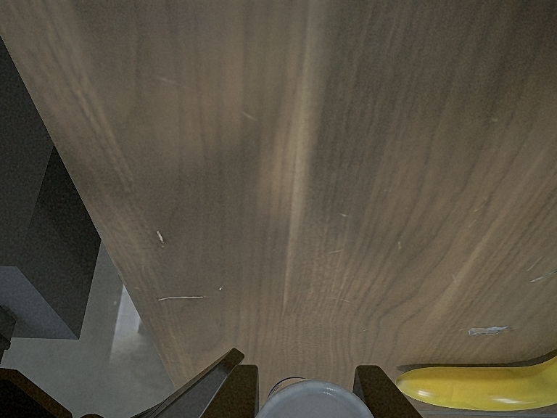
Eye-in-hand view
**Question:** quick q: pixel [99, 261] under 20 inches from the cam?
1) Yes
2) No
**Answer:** 2) No

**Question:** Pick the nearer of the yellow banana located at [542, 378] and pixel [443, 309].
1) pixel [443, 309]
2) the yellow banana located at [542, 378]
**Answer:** 1) pixel [443, 309]

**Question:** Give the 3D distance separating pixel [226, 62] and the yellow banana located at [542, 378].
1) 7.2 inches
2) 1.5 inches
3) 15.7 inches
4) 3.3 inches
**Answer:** 3) 15.7 inches

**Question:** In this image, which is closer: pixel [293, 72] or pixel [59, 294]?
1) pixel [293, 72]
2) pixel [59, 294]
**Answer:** 1) pixel [293, 72]

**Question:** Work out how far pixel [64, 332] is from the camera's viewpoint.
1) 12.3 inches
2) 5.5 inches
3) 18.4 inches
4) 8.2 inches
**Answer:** 3) 18.4 inches

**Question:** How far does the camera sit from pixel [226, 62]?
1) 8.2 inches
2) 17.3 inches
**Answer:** 1) 8.2 inches

